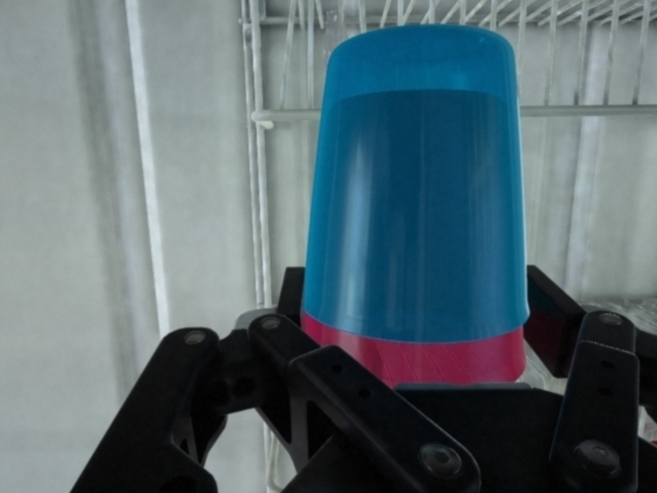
Operator: Determine whether the point at (129, 295) or the blue cup seen at (384, 219) is closer to the camera.
Robot: blue cup seen at (384, 219)
Operator: What is the depth value of the point at (602, 355), in cm? Round it. Leave out the unit.
Robot: 9
Operator: From the point at (529, 70), how far is the blue cup seen at (384, 219), in cm? Round it. Leave out the unit.
Robot: 25
